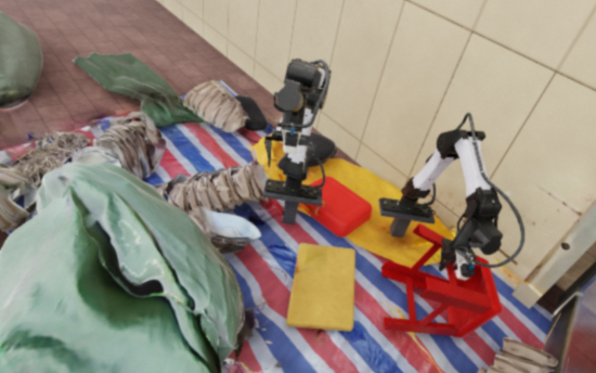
Need depth of the red plastic stool at (480, 308) from the camera. (Unit: meters) No need to be exact.
Answer:
1.1 metres
Next, the distance between the point at (290, 20) and the big green sack at (143, 228). (Unit: meters) No need to be exact.
Answer:
1.6 metres
Tell me the distance from the camera to the point at (558, 355). (Unit: meters) No need to be exact.
Answer:
1.1 metres
